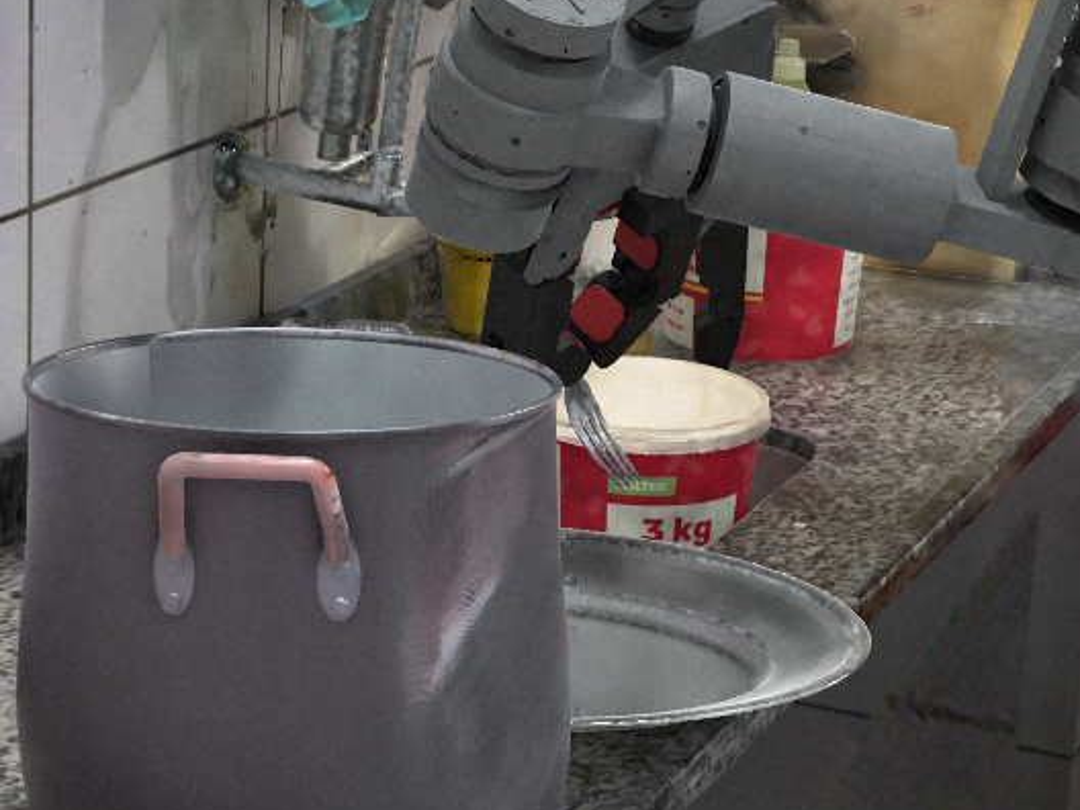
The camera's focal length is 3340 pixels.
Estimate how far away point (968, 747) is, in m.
2.966
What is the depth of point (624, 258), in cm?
215.3
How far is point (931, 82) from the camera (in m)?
2.914
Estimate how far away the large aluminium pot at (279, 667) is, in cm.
160.9
